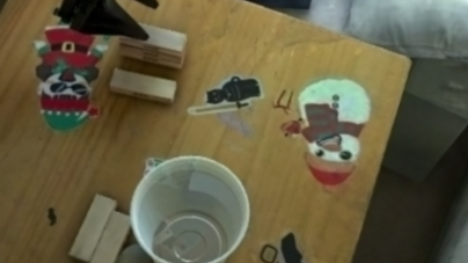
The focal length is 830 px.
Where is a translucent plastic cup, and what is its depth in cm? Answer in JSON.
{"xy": [198, 236], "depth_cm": 94.7}
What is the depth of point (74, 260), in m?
0.920
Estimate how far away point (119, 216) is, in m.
0.930
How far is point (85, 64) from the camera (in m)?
1.009
